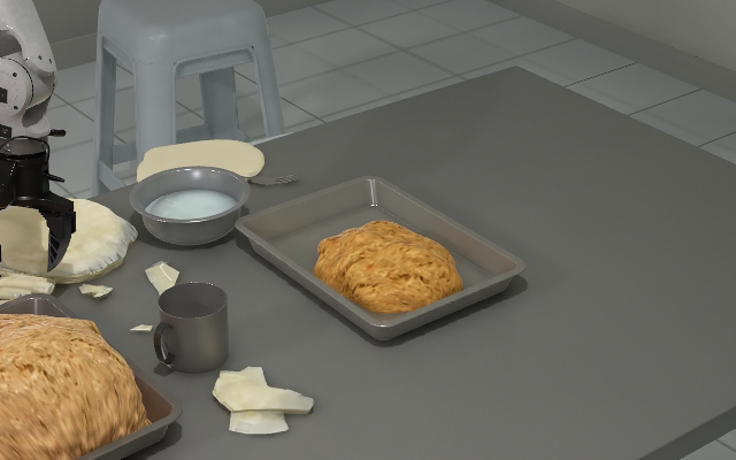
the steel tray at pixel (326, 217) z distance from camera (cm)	224
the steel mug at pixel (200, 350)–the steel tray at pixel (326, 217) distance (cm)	45
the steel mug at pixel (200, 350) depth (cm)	186
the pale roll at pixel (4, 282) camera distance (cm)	202
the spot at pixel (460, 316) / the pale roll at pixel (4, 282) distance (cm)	65
